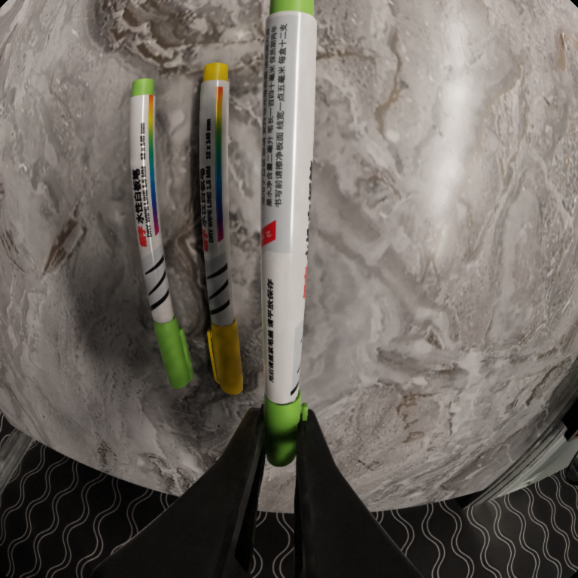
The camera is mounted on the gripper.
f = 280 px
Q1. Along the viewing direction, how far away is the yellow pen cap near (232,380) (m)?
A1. About 0.124 metres from the camera.

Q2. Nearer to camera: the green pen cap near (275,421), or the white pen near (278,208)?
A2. The closer one is the white pen.

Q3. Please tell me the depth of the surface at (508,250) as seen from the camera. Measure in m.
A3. I'd estimate 0.102 metres.

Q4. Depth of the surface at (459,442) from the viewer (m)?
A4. 0.172 metres or so.

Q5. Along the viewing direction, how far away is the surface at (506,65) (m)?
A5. 0.064 metres or so.

